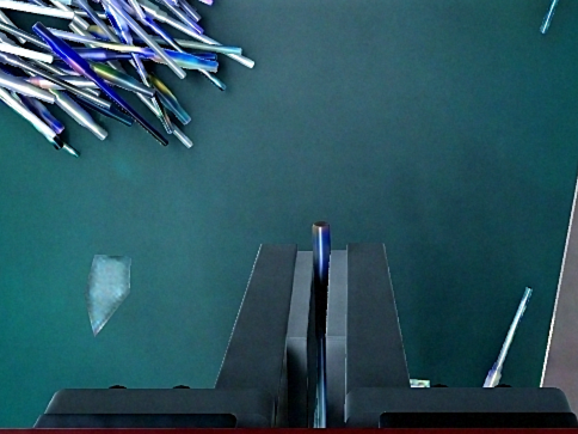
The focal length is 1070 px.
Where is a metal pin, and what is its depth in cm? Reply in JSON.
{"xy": [128, 84], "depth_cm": 31.5}
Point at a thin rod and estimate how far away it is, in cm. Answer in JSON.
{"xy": [493, 381], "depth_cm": 36.3}
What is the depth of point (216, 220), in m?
0.346
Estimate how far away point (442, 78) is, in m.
0.329
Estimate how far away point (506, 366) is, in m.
0.365
